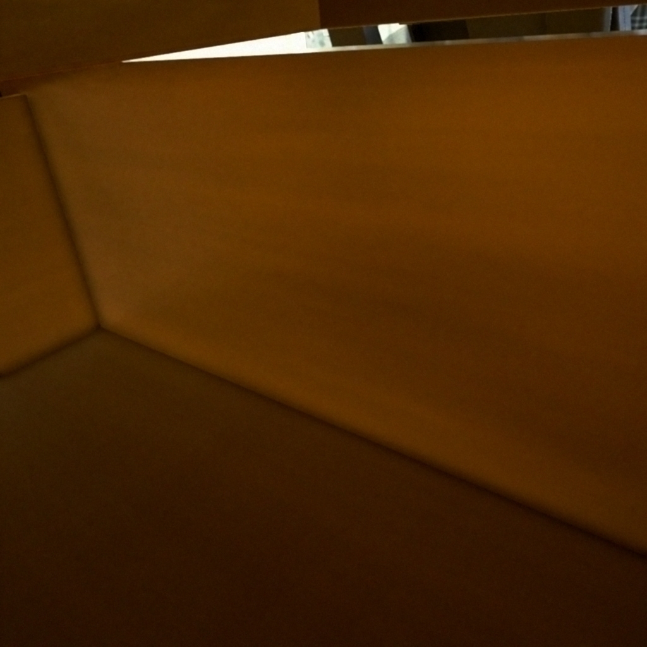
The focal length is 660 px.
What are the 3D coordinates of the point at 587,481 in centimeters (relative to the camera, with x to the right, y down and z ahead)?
(8.9, 5.4, 22.4)

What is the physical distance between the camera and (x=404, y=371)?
0.859 feet

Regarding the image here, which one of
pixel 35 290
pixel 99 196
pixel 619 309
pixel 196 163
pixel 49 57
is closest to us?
pixel 49 57

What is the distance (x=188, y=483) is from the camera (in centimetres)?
28.5

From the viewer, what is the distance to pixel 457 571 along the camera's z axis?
0.226 metres

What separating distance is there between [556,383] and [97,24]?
0.548 feet

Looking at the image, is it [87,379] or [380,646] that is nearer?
[380,646]

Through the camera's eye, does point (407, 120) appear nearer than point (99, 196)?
Yes

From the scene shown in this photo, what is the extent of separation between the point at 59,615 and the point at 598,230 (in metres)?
0.217

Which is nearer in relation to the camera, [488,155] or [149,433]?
[488,155]

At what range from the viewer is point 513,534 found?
0.777 ft

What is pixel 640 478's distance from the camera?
21.0 cm

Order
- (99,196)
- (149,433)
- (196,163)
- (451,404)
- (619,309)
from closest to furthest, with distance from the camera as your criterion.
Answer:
(619,309), (451,404), (196,163), (149,433), (99,196)

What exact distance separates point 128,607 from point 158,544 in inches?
1.13

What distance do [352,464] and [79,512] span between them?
0.116m

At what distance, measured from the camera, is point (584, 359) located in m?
0.205

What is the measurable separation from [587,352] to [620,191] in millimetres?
52

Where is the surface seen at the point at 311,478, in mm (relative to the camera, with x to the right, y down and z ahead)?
(-5, 65, 278)

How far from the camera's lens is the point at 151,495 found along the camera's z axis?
0.281m

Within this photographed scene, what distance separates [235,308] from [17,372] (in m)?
0.163

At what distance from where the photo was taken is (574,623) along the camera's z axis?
0.203 meters

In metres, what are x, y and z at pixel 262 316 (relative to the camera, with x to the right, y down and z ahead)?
(-0.028, -0.003, 0.310)

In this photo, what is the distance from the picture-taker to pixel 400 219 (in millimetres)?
230
